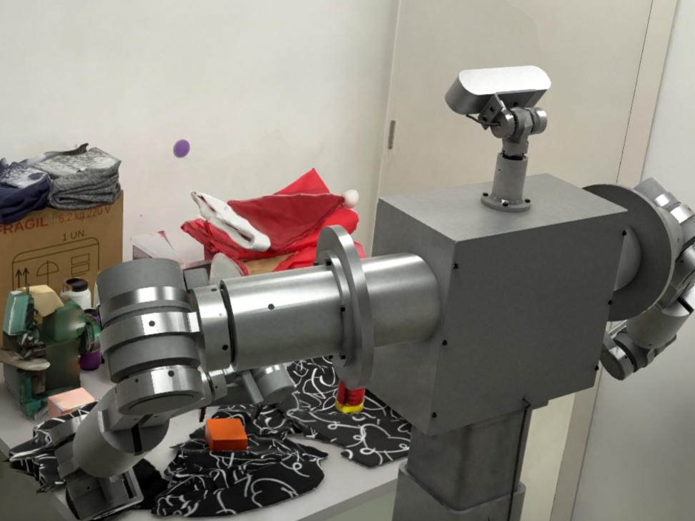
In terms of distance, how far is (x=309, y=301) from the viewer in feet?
4.650

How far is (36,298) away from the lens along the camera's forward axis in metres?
2.215

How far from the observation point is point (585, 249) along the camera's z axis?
1.568 meters

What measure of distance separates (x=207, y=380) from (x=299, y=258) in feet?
2.235

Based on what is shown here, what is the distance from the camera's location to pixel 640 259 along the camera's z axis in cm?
172.3

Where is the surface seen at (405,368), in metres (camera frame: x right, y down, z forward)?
(0.080, 0.148, 1.546)

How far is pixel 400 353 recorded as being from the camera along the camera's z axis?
1.552m

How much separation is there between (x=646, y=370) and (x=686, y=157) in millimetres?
549

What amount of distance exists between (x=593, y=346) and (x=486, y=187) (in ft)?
0.943

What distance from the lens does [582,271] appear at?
158.2cm

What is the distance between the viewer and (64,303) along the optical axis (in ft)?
7.450

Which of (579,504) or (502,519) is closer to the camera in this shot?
(502,519)

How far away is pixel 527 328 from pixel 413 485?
0.332 metres

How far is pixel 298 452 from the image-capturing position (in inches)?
85.77

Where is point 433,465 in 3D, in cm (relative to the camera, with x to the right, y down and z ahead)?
(12.8, 30.8, 168.8)

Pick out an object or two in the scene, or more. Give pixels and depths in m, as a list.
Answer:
- red santa hat [296,220]: 2.502 m
- green machine [52,346]: 2.263 m
- folded grey cloth [72,182]: 2.375 m
- orange box [229,430]: 2.150 m

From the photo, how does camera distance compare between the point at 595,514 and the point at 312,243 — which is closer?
the point at 312,243

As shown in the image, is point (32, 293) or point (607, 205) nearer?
point (607, 205)
